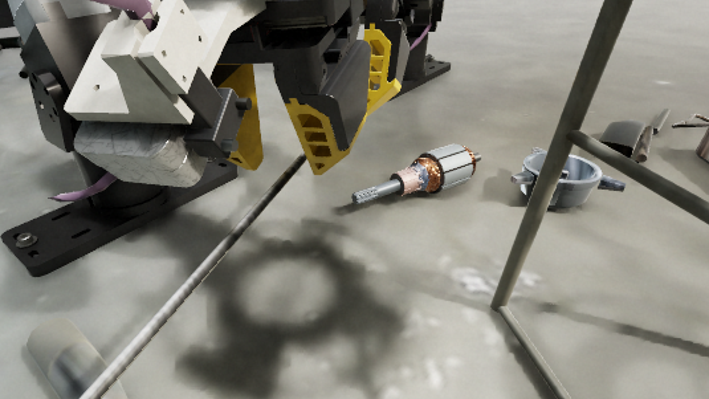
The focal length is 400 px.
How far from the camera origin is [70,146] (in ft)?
0.90

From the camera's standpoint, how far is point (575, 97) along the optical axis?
185mm

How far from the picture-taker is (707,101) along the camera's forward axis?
1.917ft

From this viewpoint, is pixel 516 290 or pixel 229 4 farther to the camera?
pixel 516 290

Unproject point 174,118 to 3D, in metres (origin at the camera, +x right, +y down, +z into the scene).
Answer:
(-0.056, -0.025, 0.122)

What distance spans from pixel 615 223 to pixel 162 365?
347 mm

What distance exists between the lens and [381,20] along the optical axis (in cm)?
28.6

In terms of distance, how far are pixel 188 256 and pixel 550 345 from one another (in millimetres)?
247

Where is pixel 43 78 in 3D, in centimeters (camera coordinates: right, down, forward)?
(-19.8, -7.6, 24.1)

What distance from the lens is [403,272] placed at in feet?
0.94

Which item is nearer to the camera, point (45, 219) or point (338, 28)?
point (338, 28)

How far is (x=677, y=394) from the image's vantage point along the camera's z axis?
0.713 ft

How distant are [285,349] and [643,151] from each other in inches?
15.81

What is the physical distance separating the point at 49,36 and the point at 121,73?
18.7 centimetres

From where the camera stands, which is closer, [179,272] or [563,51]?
[179,272]

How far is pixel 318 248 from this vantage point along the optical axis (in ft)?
1.01

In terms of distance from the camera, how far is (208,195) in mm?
370

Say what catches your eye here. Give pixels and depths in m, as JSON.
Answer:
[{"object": "screwdriver", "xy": [90, 394], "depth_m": 0.114}]
